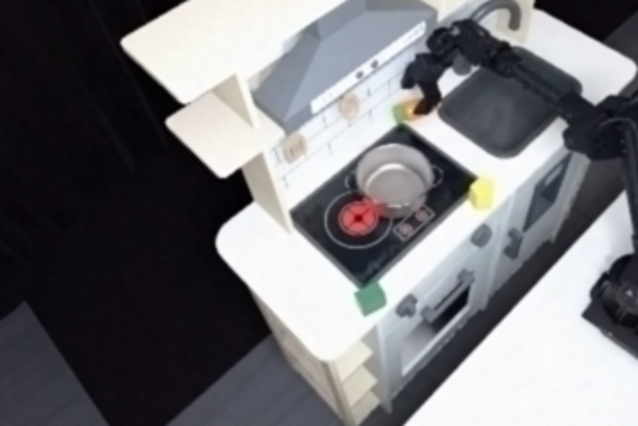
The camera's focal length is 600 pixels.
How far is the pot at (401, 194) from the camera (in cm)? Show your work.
Real size: about 12.6 cm
Edges: (368, 208), (420, 150)
Size in pixels = sqrt((420 - 368)^2 + (208 - 150)^2) = 78 px
Distance from the camera = focal length * real size / size in pixels = 600 * 12.6 / 78 = 96.9 cm
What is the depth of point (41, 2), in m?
1.308
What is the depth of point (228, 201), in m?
1.658
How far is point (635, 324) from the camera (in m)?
0.932
